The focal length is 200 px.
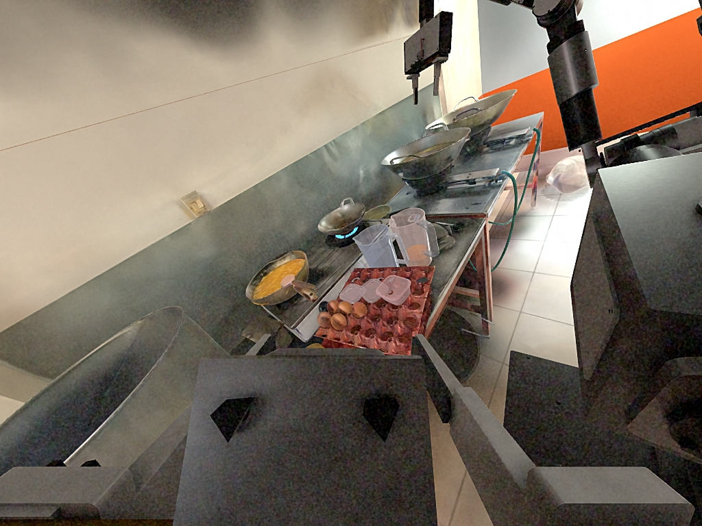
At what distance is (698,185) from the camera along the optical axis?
0.24 metres

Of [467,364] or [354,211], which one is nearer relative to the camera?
[354,211]

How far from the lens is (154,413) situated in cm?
38.2

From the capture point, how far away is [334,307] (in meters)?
0.61

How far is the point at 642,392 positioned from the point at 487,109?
165.9cm

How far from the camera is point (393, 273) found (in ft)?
2.16

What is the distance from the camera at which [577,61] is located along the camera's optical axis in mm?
453

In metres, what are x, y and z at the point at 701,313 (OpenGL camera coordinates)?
(0.275, -0.040, -0.159)

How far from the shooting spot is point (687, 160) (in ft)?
0.90

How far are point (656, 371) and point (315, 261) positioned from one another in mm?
951

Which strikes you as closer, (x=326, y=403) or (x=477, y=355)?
(x=326, y=403)

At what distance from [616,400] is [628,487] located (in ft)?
1.24

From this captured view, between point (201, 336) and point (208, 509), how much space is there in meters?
0.69

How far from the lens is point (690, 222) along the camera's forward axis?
0.21 metres

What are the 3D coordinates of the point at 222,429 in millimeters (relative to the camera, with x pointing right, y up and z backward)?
(-13, -17, -21)

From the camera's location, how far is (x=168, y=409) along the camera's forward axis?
1.323 ft

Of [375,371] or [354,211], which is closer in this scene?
[375,371]
